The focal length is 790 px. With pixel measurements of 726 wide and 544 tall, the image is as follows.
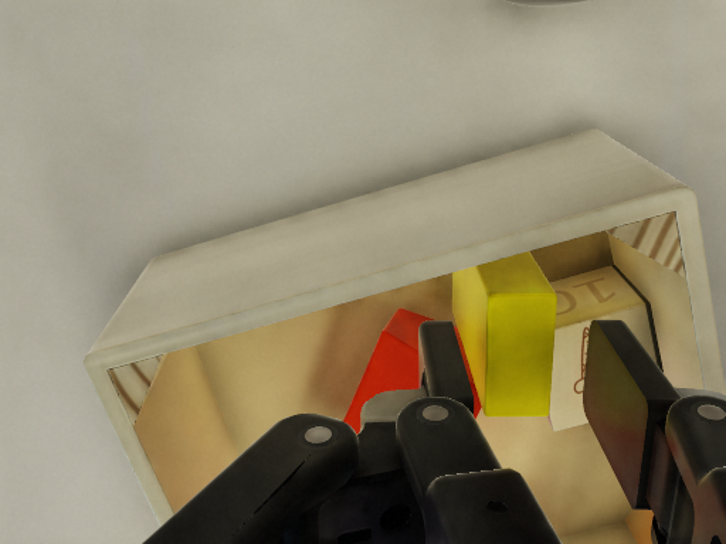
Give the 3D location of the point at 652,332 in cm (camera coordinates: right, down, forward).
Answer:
(7.3, 1.5, 20.1)

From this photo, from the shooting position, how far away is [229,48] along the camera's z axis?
0.21m

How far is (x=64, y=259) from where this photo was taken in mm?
226

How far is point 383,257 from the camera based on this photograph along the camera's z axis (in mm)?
170

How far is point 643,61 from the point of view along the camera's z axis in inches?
8.26

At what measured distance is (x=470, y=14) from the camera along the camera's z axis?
8.08 inches

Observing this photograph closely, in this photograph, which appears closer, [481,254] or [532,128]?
[481,254]

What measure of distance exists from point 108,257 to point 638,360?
0.15 meters

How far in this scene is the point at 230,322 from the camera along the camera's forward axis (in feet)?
0.55

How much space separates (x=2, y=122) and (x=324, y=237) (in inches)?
3.71

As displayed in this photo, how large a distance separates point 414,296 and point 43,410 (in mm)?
119

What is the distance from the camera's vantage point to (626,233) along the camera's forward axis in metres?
0.16

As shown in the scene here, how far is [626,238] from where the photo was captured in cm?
16.2

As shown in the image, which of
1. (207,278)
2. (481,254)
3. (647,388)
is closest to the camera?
(647,388)

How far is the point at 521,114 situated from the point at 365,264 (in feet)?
0.24

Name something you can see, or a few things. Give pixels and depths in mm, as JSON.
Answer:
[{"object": "yellow block", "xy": [516, 339], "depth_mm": 168}]

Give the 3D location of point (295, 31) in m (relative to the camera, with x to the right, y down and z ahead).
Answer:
(-0.017, -0.062, 0.206)

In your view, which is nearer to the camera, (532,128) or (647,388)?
(647,388)
